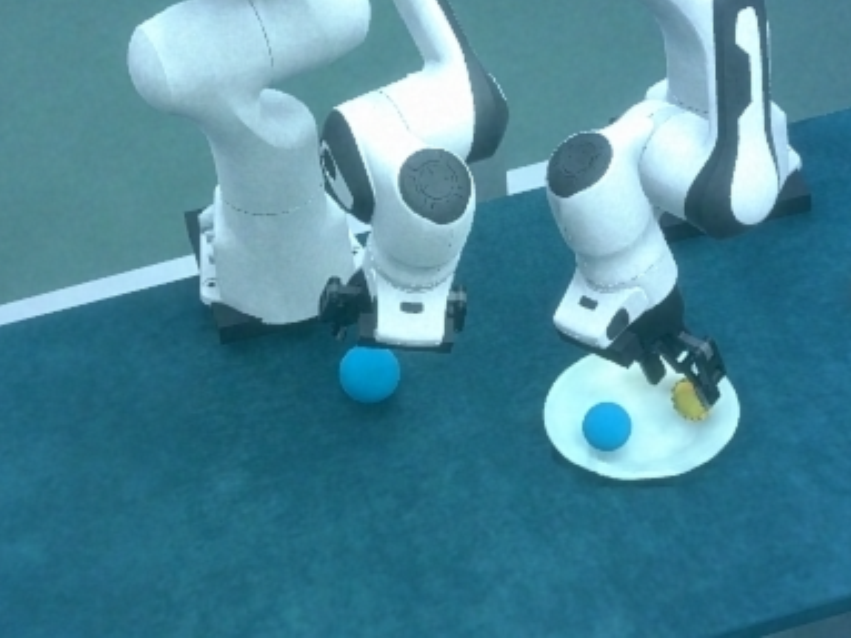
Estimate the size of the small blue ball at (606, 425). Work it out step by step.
True size ≈ 4.9 cm
Opposite edges: (606, 402), (606, 450)
Size in the image = 450 − 402 = 48 px
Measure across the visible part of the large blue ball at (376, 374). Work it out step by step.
True size ≈ 6.1 cm
Opposite edges: (340, 374), (399, 374)
Size in the image = 399 − 340 = 59 px
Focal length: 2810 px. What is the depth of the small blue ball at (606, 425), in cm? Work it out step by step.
Depth = focal length × true size / size in the image = 2810 × 4.9 / 48 = 286.9 cm
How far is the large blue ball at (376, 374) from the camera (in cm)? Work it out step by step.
Depth = focal length × true size / size in the image = 2810 × 6.1 / 59 = 290.5 cm
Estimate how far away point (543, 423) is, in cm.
290.1
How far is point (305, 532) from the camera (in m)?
2.81
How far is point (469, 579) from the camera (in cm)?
274.5
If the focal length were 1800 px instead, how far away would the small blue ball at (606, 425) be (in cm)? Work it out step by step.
Depth = focal length × true size / size in the image = 1800 × 4.9 / 48 = 183.8 cm
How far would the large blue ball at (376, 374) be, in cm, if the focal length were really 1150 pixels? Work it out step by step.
Depth = focal length × true size / size in the image = 1150 × 6.1 / 59 = 118.9 cm
